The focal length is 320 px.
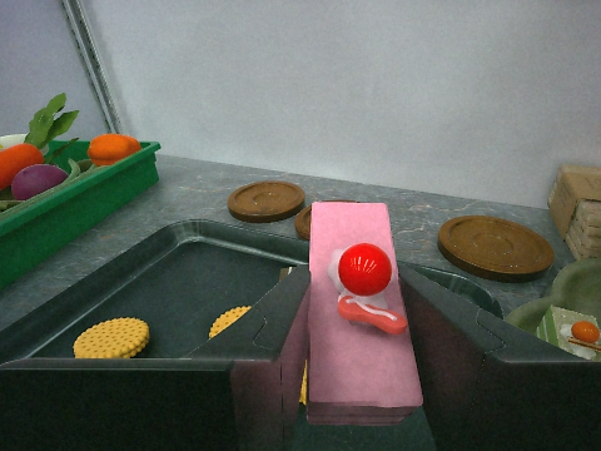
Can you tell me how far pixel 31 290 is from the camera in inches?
13.00

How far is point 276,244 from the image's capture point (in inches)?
13.41

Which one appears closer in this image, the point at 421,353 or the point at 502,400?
the point at 502,400

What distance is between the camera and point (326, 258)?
0.099 metres

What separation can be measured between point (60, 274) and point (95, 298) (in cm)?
8.3

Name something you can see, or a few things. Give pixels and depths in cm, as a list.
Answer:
- brown coaster (521, 248): 31.9 cm
- orange carrot (0, 165): 40.3 cm
- green vegetable basket (82, 203): 40.9 cm
- pink cake slice (357, 238): 10.3 cm

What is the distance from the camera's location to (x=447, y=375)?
0.067 metres

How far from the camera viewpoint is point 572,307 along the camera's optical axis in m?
0.253

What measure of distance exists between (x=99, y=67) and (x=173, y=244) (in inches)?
19.77

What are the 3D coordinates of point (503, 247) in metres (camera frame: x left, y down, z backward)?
(-0.217, 0.024, -0.328)

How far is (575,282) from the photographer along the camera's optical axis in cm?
27.1

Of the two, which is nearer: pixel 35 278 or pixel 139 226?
pixel 35 278

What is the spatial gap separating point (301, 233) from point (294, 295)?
285 millimetres

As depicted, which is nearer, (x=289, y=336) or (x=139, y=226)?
(x=289, y=336)

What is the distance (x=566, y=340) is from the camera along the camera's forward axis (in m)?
0.191

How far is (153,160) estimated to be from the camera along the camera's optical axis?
1.749 ft

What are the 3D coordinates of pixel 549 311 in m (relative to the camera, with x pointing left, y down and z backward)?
(-0.176, 0.061, -0.216)

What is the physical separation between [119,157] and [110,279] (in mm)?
243
